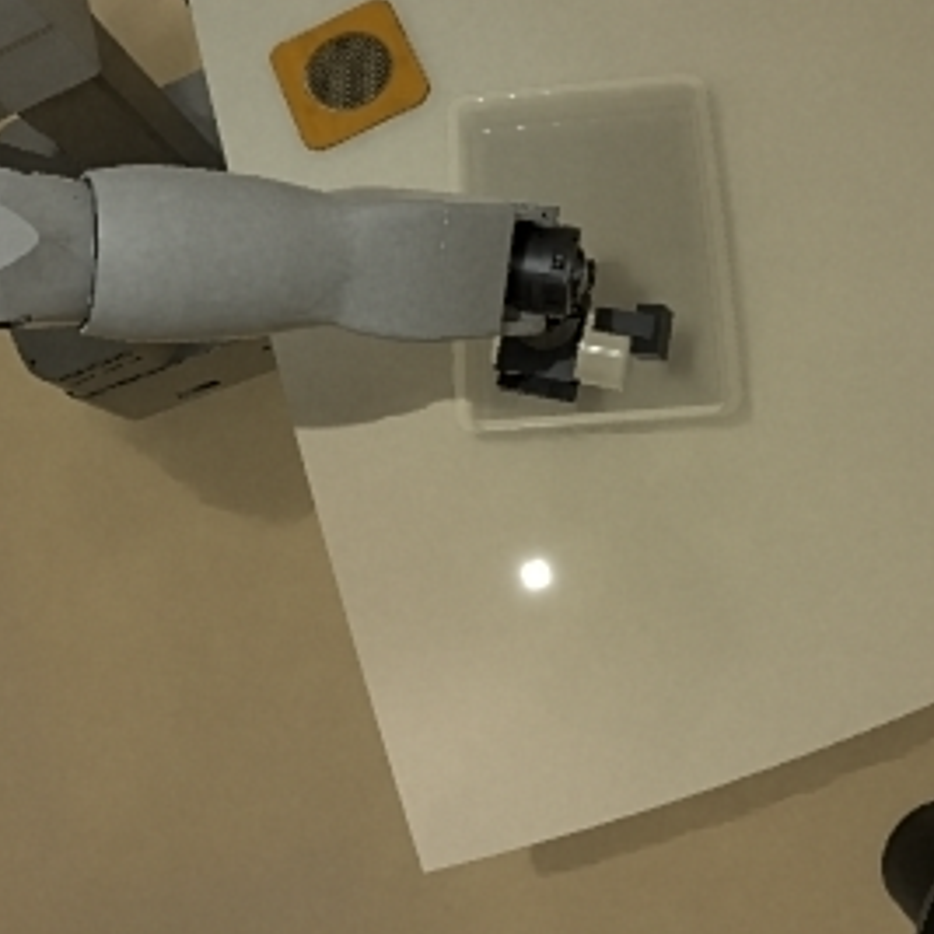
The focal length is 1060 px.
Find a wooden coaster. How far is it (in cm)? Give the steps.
Pixel: (327, 103)
Edge pixels: (287, 105), (408, 44)
Size in pixels = √((408 − 287)² + (105 − 44)²) = 136 px
Actual size ≈ 14.4 cm
Depth = focal length × actual size / size in pixels = 1060 × 14.4 / 136 = 112.2 cm
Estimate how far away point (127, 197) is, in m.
0.570
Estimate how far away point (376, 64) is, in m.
1.097
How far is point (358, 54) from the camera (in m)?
1.106
